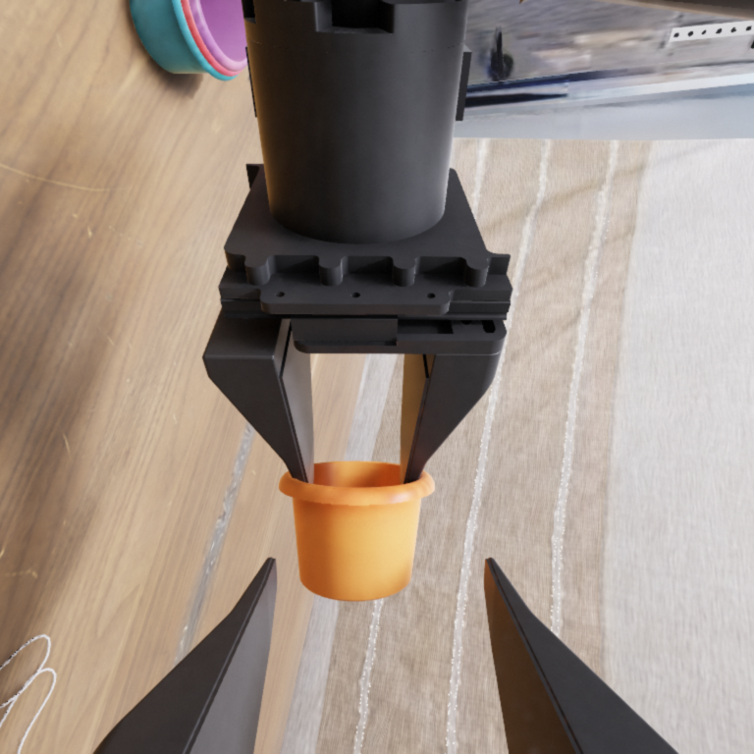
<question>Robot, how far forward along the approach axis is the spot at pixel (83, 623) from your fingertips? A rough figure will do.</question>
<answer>11 cm.</answer>
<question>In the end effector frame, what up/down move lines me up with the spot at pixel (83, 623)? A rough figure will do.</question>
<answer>A correction of 12 cm down.</answer>
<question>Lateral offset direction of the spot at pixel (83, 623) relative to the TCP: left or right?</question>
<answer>Should be left.</answer>
